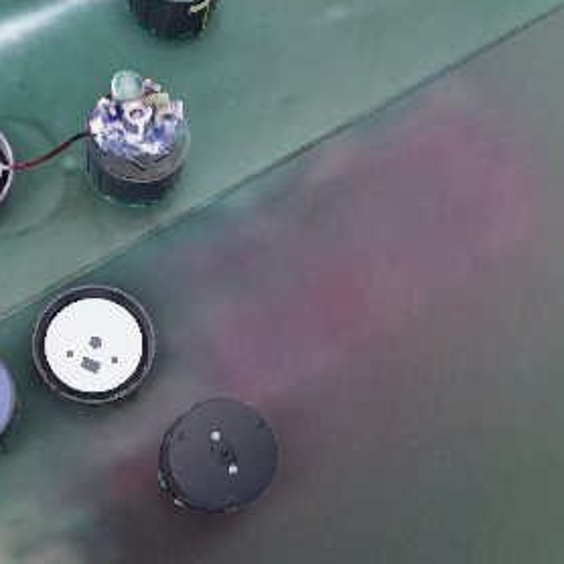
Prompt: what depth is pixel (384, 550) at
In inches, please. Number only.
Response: 20.6

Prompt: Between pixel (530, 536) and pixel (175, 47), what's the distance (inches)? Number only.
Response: 14.7

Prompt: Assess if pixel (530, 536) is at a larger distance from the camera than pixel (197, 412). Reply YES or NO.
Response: YES.

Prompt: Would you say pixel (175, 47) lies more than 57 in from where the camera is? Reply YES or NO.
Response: NO.

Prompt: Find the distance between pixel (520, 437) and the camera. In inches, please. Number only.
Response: 22.0

